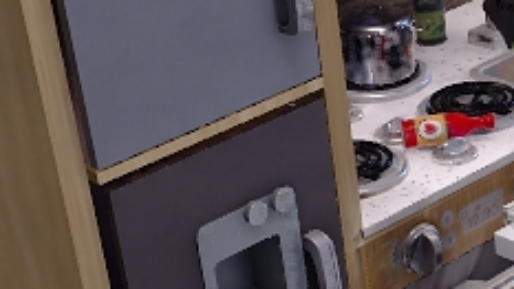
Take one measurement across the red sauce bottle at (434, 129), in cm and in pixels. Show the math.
Actual span ≈ 10.6 cm
Opposite edges: (401, 135), (493, 119)
Span in pixels = sqrt((493 - 401)^2 + (135 - 119)^2) = 93 px
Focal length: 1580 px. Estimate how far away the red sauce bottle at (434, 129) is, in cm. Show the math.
Depth = focal length * actual span / span in pixels = 1580 * 10.6 / 93 = 180.1 cm
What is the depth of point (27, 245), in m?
1.48
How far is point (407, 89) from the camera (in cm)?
191.3
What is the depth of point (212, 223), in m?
1.48
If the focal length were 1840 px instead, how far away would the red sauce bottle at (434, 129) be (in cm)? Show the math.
Depth = focal length * actual span / span in pixels = 1840 * 10.6 / 93 = 209.7 cm
